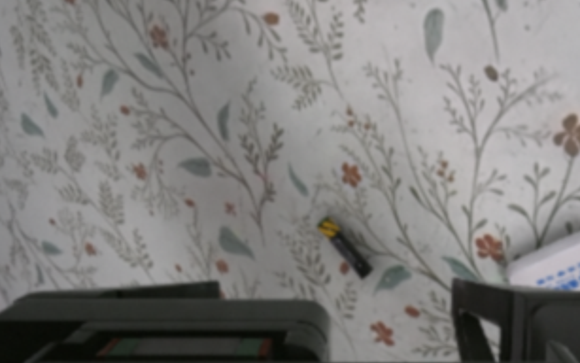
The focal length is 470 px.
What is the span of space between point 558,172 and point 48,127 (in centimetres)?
40.1

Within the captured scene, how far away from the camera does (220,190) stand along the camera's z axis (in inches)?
13.55

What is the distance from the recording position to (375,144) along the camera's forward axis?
0.865 feet

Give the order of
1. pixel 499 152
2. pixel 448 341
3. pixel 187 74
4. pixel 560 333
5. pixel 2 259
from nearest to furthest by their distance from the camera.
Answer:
1. pixel 560 333
2. pixel 499 152
3. pixel 448 341
4. pixel 187 74
5. pixel 2 259

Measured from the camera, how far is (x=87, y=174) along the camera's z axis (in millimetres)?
425

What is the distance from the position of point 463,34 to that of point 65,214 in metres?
0.38

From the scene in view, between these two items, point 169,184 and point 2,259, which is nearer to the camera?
point 169,184

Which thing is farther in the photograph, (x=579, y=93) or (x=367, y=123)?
(x=367, y=123)

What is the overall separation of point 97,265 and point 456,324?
0.37 meters

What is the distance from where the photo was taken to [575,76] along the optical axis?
195mm

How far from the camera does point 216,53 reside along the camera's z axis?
1.017 feet

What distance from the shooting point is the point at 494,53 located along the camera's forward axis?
0.696 feet

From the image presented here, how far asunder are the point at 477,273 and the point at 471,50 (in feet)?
0.39

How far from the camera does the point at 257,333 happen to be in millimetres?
94

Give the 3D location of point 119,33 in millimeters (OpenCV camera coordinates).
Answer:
(-117, -106, 354)

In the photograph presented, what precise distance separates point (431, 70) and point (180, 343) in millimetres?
187

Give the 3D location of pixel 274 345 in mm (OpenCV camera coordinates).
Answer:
(-2, 31, 94)

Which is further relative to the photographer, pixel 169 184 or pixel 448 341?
pixel 169 184

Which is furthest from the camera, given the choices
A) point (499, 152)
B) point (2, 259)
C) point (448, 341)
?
point (2, 259)

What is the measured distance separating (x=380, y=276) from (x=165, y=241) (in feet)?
0.61

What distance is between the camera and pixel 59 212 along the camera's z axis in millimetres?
466

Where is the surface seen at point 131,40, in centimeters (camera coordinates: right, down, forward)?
(-10.8, -9.9, 35.0)

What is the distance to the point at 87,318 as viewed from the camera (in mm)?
104
